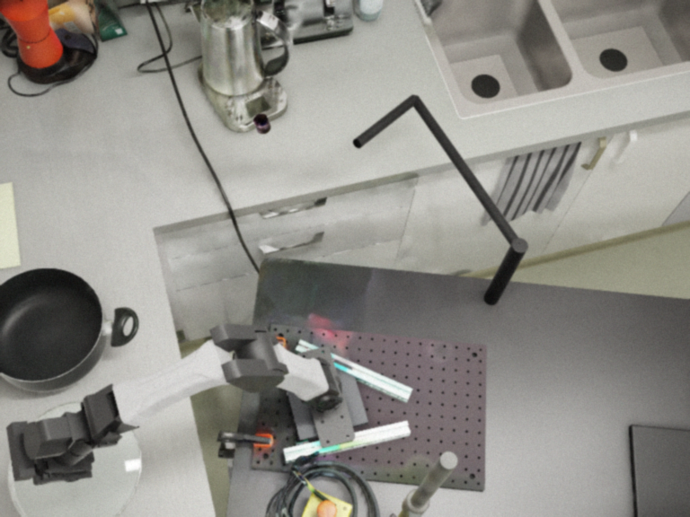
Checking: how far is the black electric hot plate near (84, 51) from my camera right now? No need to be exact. It's roughly 2.1 metres from the lens.
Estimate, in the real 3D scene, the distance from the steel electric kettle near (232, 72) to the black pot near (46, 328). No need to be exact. approx 0.7 metres
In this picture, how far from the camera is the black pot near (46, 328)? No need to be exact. 1.9 metres or so.
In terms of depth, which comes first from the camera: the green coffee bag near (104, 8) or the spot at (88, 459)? It's the spot at (88, 459).
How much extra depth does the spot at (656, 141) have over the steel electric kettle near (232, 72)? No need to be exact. About 0.4 metres further away.
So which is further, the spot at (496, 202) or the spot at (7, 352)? The spot at (496, 202) sits farther back.
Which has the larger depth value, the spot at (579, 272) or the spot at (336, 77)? The more distant is the spot at (579, 272).
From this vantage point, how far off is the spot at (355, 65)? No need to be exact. It's about 2.2 metres away.
